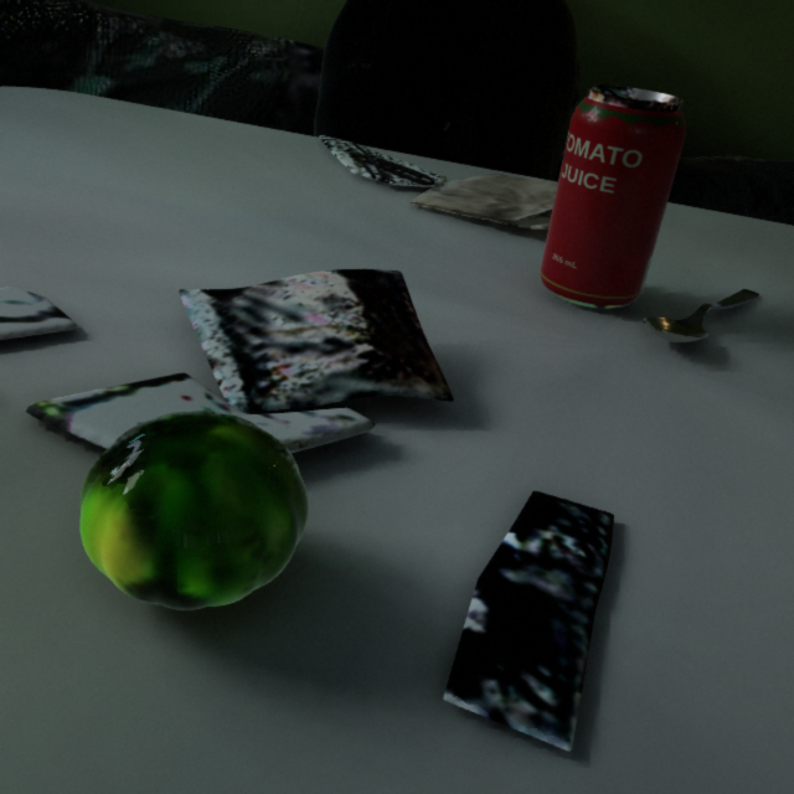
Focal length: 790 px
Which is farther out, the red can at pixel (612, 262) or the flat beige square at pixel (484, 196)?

The flat beige square.

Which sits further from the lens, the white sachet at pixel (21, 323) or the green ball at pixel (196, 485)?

The white sachet.

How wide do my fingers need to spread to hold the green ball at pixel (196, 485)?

6.3 centimeters.

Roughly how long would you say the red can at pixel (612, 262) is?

13.5 centimeters.

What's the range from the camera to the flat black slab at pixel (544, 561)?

26.6 centimeters.

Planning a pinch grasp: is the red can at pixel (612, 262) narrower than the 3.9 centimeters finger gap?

No.

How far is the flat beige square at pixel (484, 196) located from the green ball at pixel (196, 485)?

50.9 centimeters.

